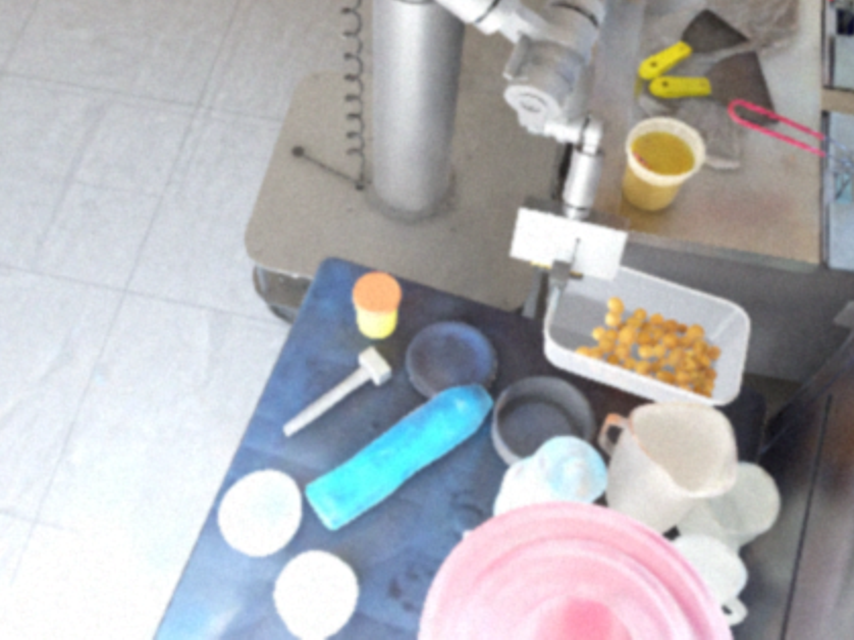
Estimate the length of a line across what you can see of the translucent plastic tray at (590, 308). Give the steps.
Real size ≈ 17.6 cm
Opposite edges: (630, 391), (666, 281)
Size in pixels = sqrt((666 - 630)^2 + (391 - 281)^2) = 116 px
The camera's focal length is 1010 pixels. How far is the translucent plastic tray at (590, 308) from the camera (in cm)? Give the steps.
Distance from the camera = focal length * real size / size in pixels = 1010 * 17.6 / 116 = 153.2 cm
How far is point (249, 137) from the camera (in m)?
2.747
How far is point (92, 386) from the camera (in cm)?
241.2
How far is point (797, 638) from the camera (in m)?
1.117
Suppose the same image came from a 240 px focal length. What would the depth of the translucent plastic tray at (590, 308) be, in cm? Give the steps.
Distance from the camera = focal length * real size / size in pixels = 240 * 17.6 / 116 = 36.4 cm
